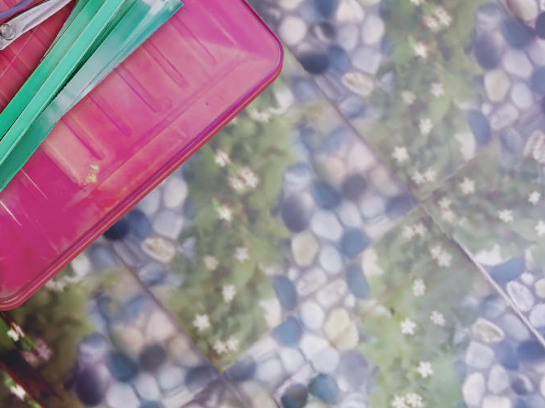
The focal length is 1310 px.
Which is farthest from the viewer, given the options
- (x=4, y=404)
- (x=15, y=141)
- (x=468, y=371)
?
(x=468, y=371)

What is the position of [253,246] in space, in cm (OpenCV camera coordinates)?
(-2.8, 6.3, 196.0)

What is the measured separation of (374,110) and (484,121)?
0.177 metres

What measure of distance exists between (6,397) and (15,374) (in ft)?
0.117

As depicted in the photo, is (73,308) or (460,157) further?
(460,157)

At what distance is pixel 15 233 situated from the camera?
1.399m

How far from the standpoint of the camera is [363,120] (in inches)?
79.58

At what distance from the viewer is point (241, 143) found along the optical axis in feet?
6.499

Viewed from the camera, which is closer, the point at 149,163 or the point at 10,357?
the point at 149,163

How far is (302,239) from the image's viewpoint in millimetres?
1975

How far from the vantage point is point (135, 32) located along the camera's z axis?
144.5 centimetres

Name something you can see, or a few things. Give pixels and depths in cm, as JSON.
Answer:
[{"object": "green strip", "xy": [135, 11], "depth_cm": 144.4}, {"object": "brown handled scissors", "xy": [7, 28], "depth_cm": 141.7}]

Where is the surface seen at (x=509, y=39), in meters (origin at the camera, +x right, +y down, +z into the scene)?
(0.373, -0.259, 2.084)

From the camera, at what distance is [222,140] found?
6.484ft

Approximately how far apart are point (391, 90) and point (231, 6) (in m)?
0.604

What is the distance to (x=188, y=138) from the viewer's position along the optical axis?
144.9 cm

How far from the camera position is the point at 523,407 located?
1999mm

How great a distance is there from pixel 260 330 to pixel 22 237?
61.7cm
